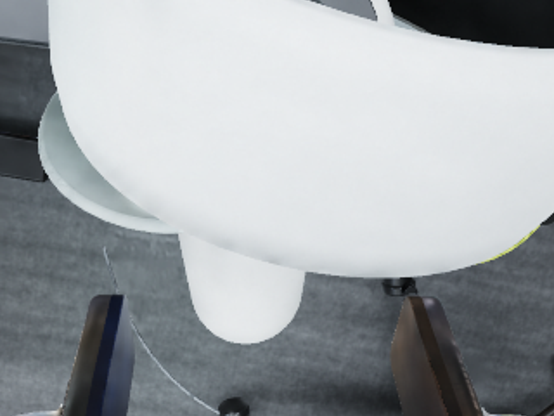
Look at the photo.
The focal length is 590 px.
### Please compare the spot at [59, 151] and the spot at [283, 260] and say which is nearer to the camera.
the spot at [283, 260]

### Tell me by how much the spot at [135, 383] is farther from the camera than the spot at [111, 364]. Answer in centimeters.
approximately 89.4 cm

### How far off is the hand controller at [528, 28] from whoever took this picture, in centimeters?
approximately 11.4 cm

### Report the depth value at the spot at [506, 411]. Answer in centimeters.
approximately 107.6 cm

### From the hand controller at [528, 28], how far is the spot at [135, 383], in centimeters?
approximately 99.3 cm

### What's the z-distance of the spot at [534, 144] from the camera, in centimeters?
approximately 6.4 cm

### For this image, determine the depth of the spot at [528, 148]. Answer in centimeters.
approximately 6.4 cm

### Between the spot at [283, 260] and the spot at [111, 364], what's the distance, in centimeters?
approximately 5.2 cm

